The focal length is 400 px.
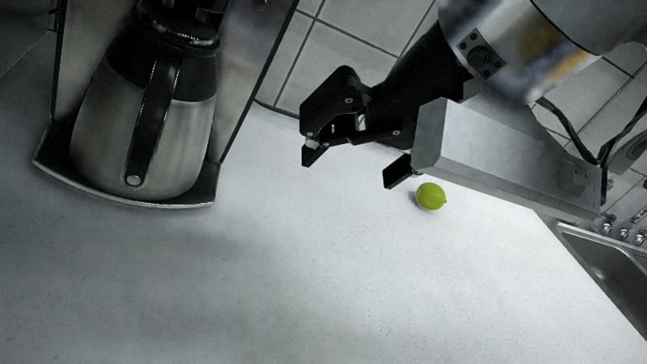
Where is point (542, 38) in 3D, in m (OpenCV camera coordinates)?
(0.110, -0.072, 0.202)

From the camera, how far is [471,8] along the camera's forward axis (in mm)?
219

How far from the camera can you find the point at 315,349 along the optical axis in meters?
0.446

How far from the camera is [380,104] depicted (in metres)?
0.289

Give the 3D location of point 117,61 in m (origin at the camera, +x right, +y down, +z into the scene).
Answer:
(-0.207, -0.120, 0.404)

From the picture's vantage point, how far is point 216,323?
16.24 inches

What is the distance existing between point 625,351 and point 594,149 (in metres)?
0.519

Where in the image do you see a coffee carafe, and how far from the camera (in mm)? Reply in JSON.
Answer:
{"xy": [125, 148], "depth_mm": 430}

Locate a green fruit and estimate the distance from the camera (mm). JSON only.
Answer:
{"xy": [425, 198], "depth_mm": 807}

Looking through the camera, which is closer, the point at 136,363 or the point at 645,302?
the point at 136,363

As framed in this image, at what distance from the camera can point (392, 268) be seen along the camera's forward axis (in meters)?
0.626

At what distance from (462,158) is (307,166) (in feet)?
0.599

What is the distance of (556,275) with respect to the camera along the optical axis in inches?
35.02

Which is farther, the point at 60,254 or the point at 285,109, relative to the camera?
the point at 285,109

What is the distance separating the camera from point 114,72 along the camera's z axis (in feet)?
1.332

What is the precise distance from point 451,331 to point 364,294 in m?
0.143

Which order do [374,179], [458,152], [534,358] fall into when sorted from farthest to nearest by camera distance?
[374,179]
[534,358]
[458,152]

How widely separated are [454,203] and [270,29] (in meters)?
0.632

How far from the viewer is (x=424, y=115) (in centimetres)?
20.7
